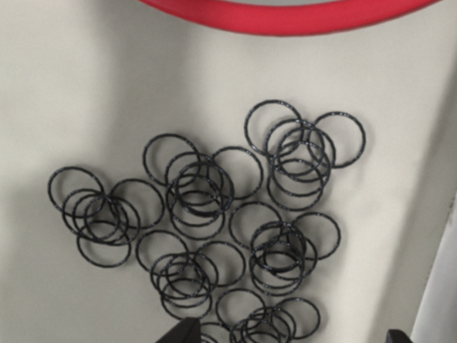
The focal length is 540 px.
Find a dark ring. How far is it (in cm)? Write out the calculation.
Position in the image: (192, 306)
Endpoints: (156, 285), (211, 285)
Apparent span = 211 − 156 = 55 px
Physical span ≈ 1.9 cm
Distance = focal length × physical span ÷ apparent span = 540 × 1.9 ÷ 55 = 18.7 cm
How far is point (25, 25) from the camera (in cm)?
15.8
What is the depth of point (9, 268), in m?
0.19
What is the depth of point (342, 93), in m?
0.17
